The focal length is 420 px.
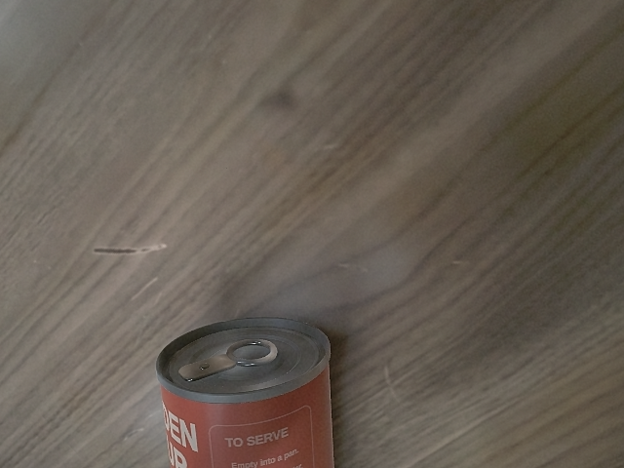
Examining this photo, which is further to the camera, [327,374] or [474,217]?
[474,217]

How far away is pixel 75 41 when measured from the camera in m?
0.185

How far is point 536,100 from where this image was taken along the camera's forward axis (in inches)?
6.60

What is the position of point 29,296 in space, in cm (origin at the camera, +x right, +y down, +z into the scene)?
(-14.7, 3.3, 21.1)

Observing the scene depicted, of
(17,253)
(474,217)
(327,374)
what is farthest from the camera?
(17,253)

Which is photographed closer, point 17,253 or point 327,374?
point 327,374

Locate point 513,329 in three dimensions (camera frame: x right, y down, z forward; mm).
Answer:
(86, 41, 184)

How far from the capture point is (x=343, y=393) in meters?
0.199

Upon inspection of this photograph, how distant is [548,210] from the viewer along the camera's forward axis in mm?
174

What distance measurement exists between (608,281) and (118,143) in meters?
0.219

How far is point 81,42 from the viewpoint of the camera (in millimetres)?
185

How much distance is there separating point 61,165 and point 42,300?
0.072 metres

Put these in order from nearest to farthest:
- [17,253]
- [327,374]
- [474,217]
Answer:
[327,374] → [474,217] → [17,253]

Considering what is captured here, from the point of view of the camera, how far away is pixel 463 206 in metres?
0.178

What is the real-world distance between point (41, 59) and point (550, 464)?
0.295 meters

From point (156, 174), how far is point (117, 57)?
0.177 ft

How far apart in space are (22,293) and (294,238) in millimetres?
147

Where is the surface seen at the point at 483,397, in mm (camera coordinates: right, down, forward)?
(76, 73, 191)

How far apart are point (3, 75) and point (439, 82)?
0.650ft

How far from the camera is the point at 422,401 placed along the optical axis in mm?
195

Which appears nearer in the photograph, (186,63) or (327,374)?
(327,374)

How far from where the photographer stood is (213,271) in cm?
19.6

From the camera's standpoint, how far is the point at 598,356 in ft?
0.598
